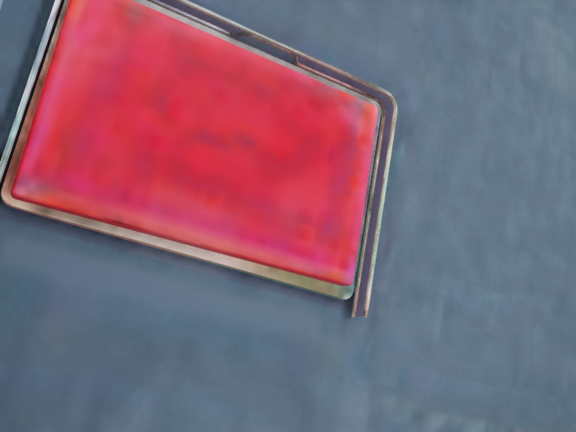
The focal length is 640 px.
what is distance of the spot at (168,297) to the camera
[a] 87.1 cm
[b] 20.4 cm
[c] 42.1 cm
b
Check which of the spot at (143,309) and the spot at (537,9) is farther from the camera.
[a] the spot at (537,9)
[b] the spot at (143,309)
a
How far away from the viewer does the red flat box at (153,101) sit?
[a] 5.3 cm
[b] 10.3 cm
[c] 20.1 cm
c
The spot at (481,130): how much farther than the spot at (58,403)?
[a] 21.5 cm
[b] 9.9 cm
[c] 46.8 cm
b
